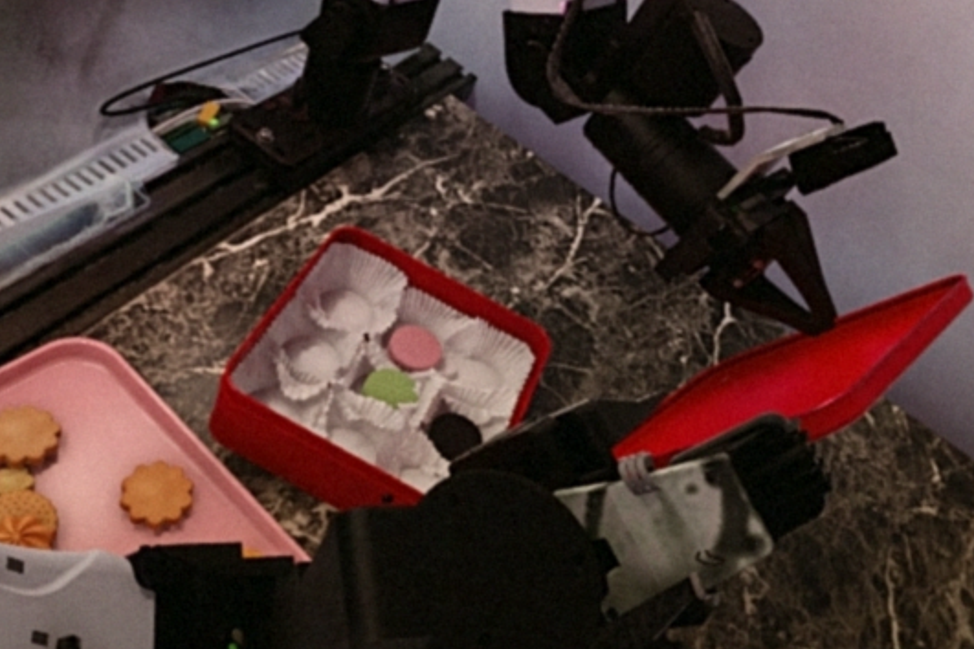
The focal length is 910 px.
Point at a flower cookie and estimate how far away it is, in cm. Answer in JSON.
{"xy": [37, 431], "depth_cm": 54.5}
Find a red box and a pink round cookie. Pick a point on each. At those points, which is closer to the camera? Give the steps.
Red box: at (305, 462), depth ≈ 57.6 cm
Pink round cookie: at (409, 352), depth ≈ 68.2 cm
Depths: 57.6 < 68.2
Closer: red box
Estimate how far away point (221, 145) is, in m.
0.79
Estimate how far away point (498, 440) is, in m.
0.36
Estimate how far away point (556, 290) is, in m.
0.81
